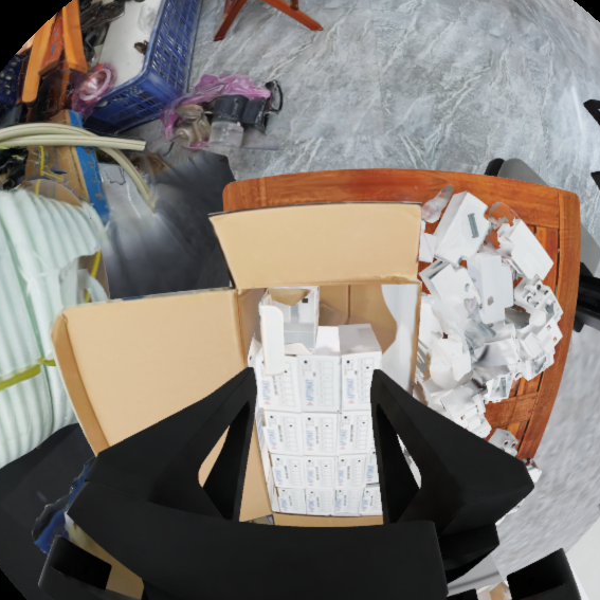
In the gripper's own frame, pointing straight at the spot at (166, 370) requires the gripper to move down.
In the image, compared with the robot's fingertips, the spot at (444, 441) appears lower.
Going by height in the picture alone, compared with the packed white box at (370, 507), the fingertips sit higher.
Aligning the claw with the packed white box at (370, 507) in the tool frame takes 2.5 inches to the right and 10.2 inches down.
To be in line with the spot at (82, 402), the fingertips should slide 8.1 inches to the left.
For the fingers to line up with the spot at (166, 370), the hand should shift 4.8 inches to the left.
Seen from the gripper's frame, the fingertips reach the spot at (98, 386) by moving 7.4 inches to the left, 2.3 inches down and 1.6 inches forward.
